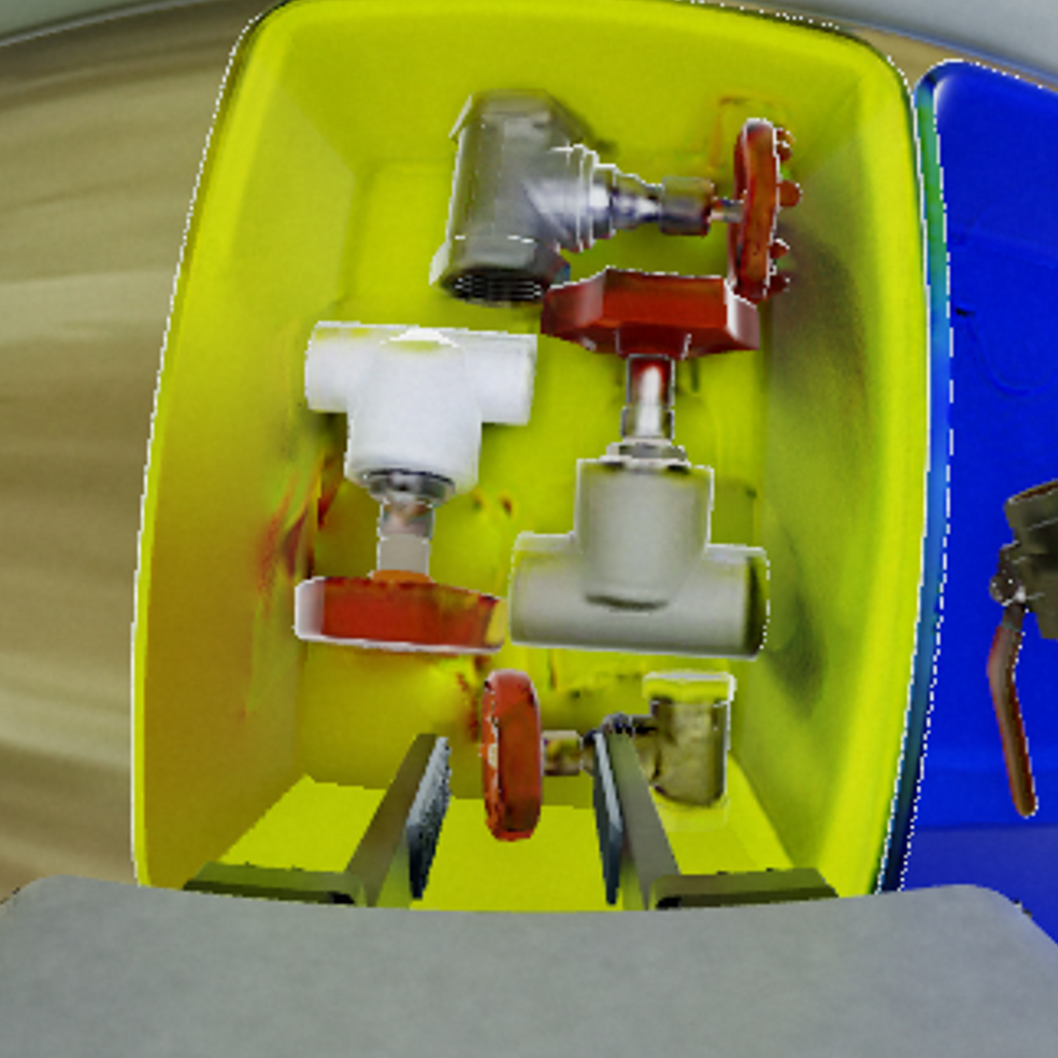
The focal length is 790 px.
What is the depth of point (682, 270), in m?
0.244
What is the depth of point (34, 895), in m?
0.089
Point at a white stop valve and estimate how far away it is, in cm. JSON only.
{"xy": [404, 401], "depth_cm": 20.5}
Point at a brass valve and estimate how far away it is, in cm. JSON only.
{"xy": [699, 748], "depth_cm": 21.9}
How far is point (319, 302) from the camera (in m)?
0.227
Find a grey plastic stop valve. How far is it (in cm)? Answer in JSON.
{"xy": [653, 496], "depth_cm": 20.3}
